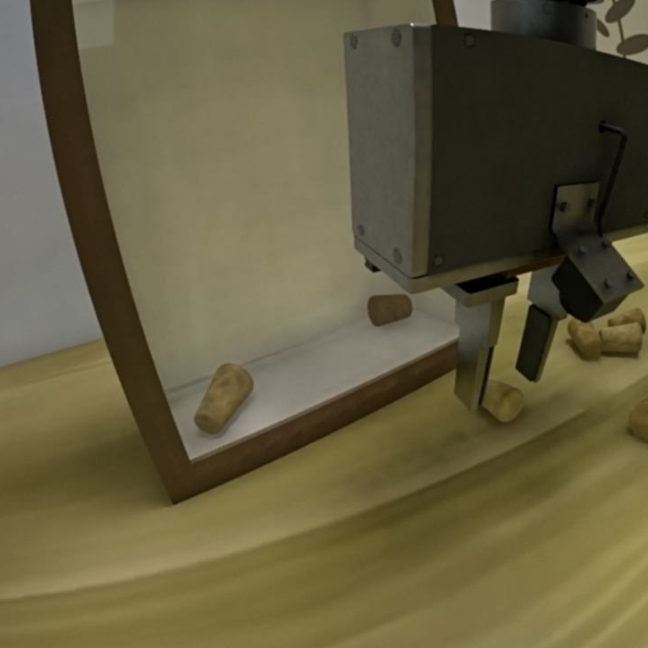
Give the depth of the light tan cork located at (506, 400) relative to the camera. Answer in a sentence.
The light tan cork located at (506, 400) is at a depth of 22.4 cm.

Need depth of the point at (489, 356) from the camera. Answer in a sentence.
The depth of the point at (489, 356) is 19.8 cm.

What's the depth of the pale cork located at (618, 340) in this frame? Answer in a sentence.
Looking through the camera, the pale cork located at (618, 340) is about 26.6 cm away.

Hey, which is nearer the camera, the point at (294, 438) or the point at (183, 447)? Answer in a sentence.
In the depth comparison of the point at (294, 438) and the point at (183, 447), the closer one is the point at (183, 447).

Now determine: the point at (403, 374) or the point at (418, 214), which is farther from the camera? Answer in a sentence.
For the point at (403, 374) versus the point at (418, 214), the deeper object is the point at (403, 374).

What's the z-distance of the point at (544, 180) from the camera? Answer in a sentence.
The range from the camera to the point at (544, 180) is 14.1 cm.

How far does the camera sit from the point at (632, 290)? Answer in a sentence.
Measured from the camera, the point at (632, 290) is 13.9 cm away.

